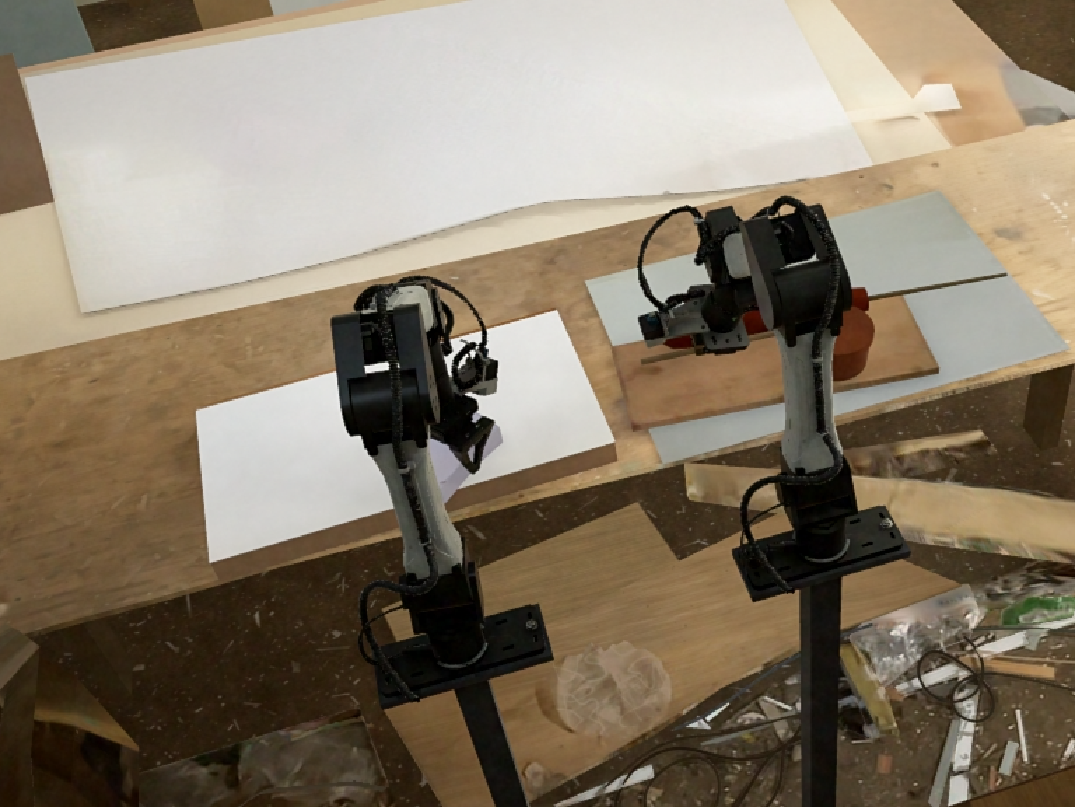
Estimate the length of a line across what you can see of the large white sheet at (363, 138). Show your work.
True span: about 157.2 cm
Edge pixels: (53, 196), (814, 55)
Span in pixels = sqrt((814 - 53)^2 + (196 - 55)^2) = 774 px
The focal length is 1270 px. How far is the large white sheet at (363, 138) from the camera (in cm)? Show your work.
Distance from the camera = focal length * true span / span in pixels = 1270 * 157.2 / 774 = 257.9 cm
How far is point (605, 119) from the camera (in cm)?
256.0
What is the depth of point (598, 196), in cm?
235.4
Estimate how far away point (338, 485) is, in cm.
170.6
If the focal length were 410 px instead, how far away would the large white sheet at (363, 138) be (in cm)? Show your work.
Distance from the camera = focal length * true span / span in pixels = 410 * 157.2 / 774 = 83.3 cm
